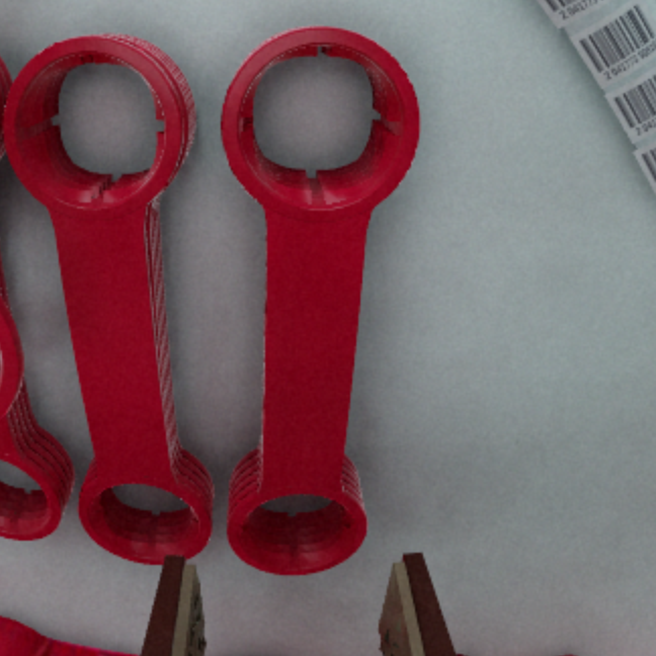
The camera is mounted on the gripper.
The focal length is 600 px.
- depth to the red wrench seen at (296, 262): 125 millimeters
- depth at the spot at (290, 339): 134 millimeters
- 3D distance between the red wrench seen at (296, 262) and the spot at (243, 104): 34 millimeters
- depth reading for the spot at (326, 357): 137 millimeters
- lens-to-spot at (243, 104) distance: 109 millimeters
